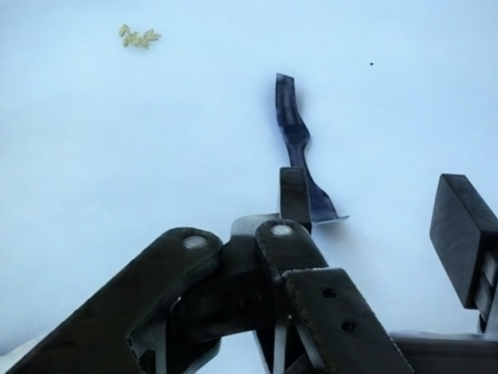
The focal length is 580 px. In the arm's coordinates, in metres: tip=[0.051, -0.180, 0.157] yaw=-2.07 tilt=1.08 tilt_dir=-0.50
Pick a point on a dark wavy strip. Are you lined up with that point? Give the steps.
Dark wavy strip: pixel (286, 104)
Going straight down, the gripper lands at: (337, 292)
Offset right in the image ≈ -0.019 m
Offset up in the image ≈ 0.094 m
Image right, in the arm's axes = (cos(yaw), sin(yaw)) = (cos(-2.07), sin(-2.07)) = (-0.479, -0.878)
Image up, in the arm's axes = (-sin(yaw), cos(yaw)) = (0.878, -0.479)
Move = offset right × image right + offset up × image up = -0.019 × (-0.479, -0.878) + 0.094 × (0.878, -0.479) = (0.092, -0.028) m
Goal = tip + move = (0.051, -0.180) + (0.092, -0.028) = (0.143, -0.208) m
Distance to move = √(0.092² + (-0.028)²) = 0.096 m
Lined up (within 0.02 m)? 0.096 ≥ 0.02, so no
